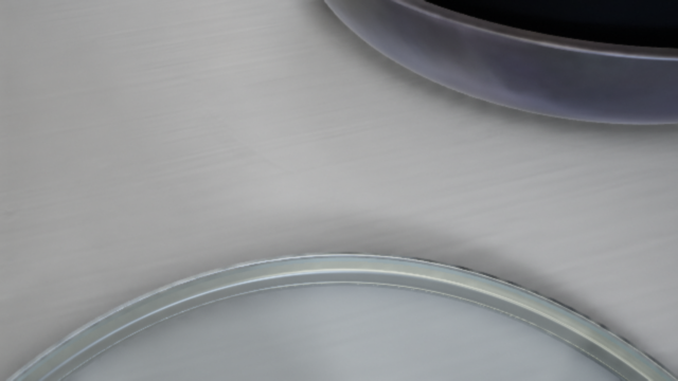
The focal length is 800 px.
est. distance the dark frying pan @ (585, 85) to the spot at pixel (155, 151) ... 168 millimeters
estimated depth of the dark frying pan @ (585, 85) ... 288 millimeters
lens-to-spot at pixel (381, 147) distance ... 323 millimeters
